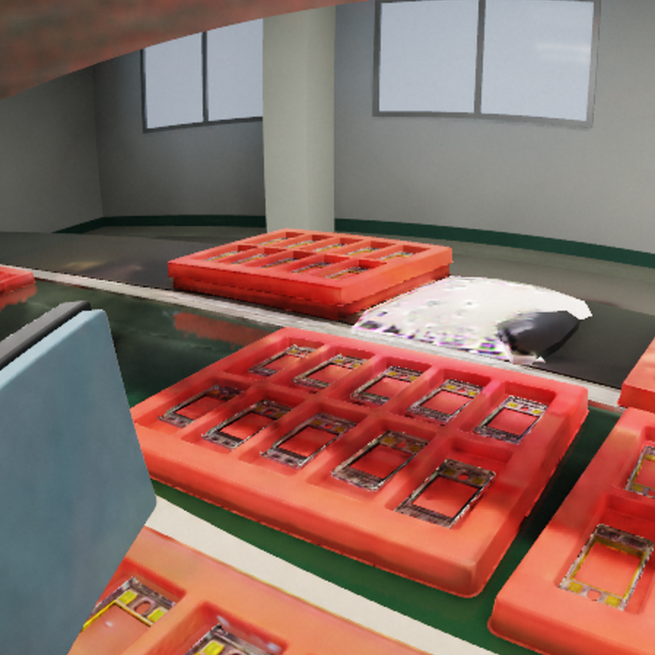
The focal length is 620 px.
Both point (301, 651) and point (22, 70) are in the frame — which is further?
point (22, 70)

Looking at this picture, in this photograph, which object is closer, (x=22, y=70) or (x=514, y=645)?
(x=514, y=645)

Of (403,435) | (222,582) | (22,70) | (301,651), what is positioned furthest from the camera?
(22,70)

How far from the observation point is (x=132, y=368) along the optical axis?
2.767 feet

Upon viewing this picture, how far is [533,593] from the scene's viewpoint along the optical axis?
351 mm

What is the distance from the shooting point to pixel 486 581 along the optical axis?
40.2 cm

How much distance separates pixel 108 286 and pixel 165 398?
2.258 ft

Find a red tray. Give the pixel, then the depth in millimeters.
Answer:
[315, 505], 464 millimeters

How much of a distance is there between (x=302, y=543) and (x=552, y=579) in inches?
7.78

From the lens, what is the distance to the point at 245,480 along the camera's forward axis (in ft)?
1.66

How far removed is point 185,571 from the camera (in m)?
0.35

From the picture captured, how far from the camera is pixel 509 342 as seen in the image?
30.63 inches

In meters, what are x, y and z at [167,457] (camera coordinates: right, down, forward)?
(-0.150, 0.113, 0.551)

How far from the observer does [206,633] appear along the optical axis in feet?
1.01

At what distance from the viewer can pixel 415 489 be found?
1.631 ft

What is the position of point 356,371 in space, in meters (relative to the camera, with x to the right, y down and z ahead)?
(0.033, 0.050, 0.704)

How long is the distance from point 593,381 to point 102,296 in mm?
954

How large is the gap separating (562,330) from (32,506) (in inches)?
32.90
